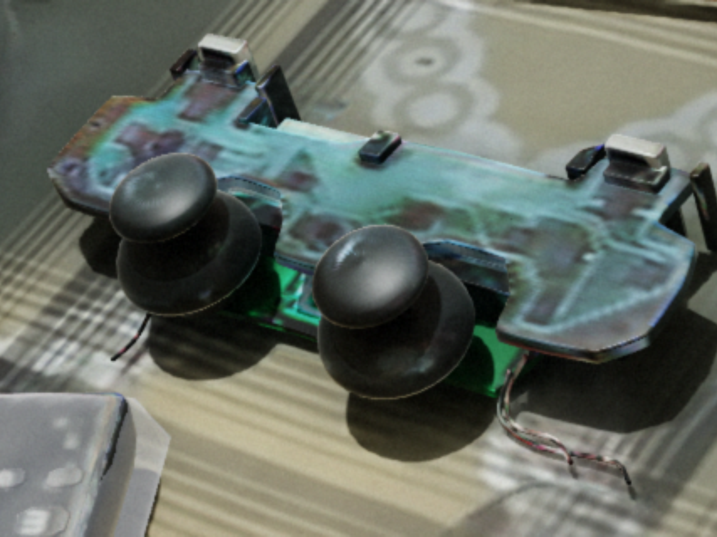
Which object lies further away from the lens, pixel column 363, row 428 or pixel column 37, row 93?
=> pixel column 37, row 93
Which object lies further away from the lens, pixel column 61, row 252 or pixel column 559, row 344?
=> pixel column 61, row 252
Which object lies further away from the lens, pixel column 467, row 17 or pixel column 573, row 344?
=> pixel column 467, row 17
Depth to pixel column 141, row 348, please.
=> 45.2 centimeters
